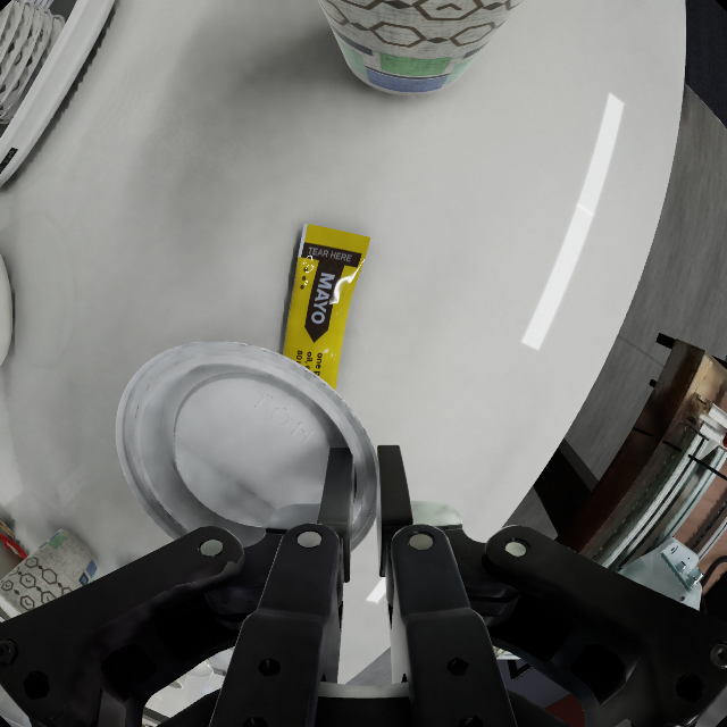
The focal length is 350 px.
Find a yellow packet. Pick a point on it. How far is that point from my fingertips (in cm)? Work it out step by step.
Where the fingertips would meet: pixel (364, 474), depth ~ 10.8 cm
Yellow packet: pixel (314, 318), depth ~ 15.4 cm
Forward = object depth - fingertip depth = 15.4 - 10.8 = 4.6 cm
Right of the fingertips ~ -2.2 cm
Down from the fingertips ~ -5.6 cm
Straight-line distance = sqrt(forward**2 + right**2 + down**2) = sqrt(4.6**2 + (-2.2)**2 + (-5.6)**2) = 7.6 cm
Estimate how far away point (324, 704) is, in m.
0.030
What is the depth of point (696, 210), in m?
0.814
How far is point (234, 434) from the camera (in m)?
0.112
